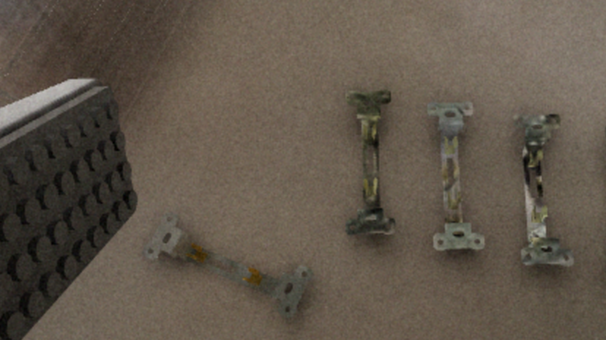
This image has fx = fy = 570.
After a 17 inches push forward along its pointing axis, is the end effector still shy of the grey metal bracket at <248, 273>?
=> no
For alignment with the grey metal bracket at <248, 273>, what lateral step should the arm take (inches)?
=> left by 3.4 inches
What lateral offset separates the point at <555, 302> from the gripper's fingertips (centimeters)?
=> right by 10.4 centimeters
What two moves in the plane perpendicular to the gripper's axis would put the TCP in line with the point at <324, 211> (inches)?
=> left by 1.6 inches and down by 5.6 inches
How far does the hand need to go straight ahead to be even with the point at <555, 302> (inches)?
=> 7.6 inches
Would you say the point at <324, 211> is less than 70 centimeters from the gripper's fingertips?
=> yes
